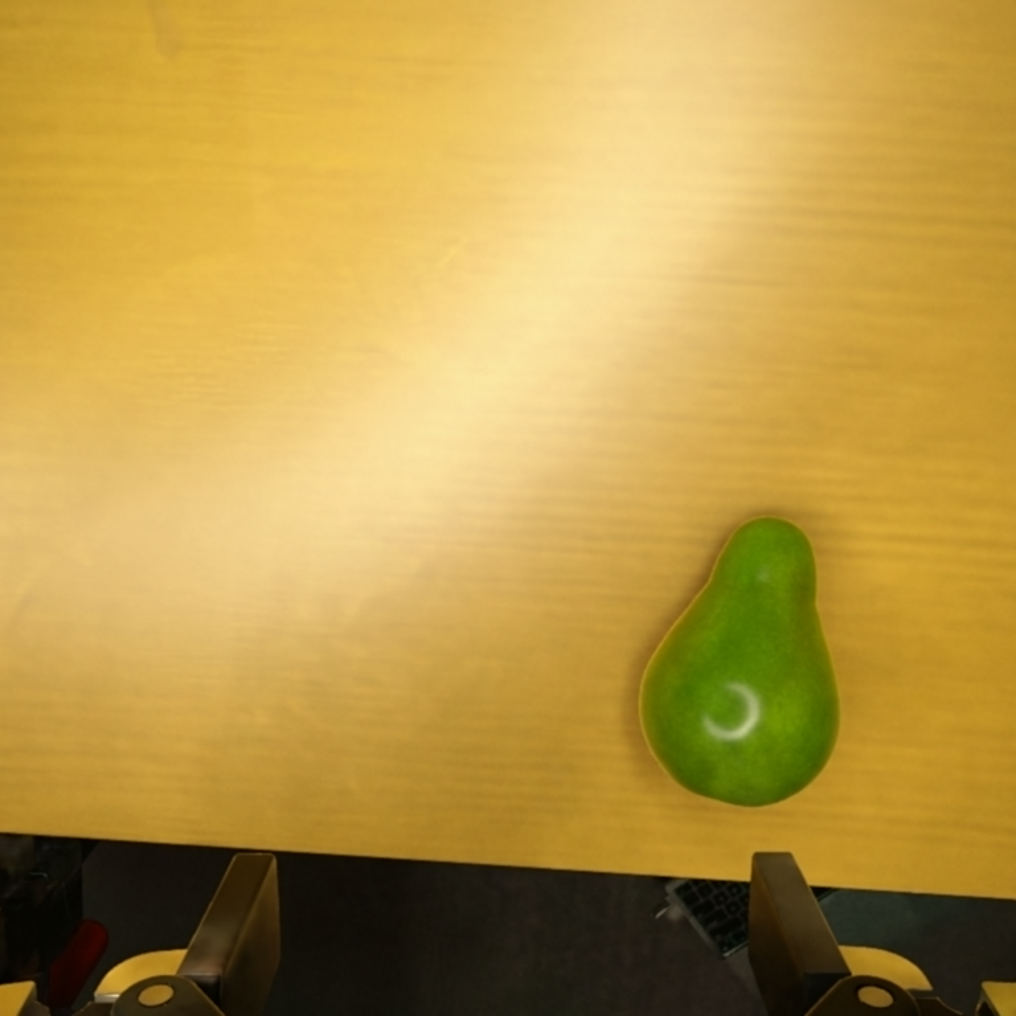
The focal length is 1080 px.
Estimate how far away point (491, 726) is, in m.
0.409
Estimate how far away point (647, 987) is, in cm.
126.3
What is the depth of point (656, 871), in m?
0.418
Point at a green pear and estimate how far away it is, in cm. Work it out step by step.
Location: (773, 713)
Edges: (714, 565), (758, 806)
Size in pixels = √((758 - 714)² + (806 - 565)²) = 245 px
True size ≈ 8.1 cm
Depth = focal length · true size / size in pixels = 1080 · 8.1 / 245 = 35.7 cm
